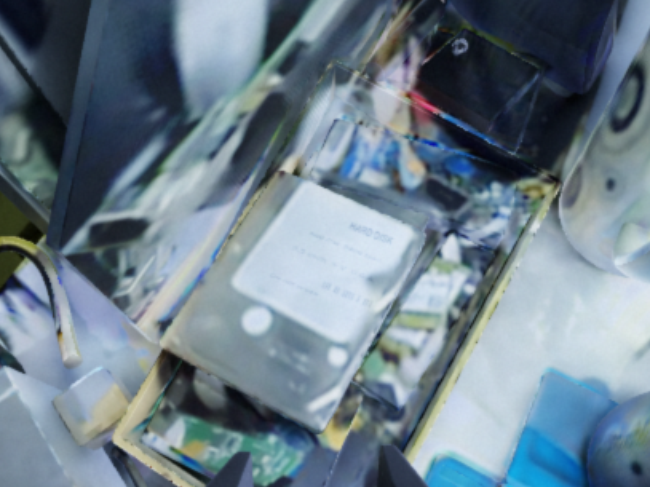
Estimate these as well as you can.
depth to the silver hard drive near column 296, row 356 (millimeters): 189
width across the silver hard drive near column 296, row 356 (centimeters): 7
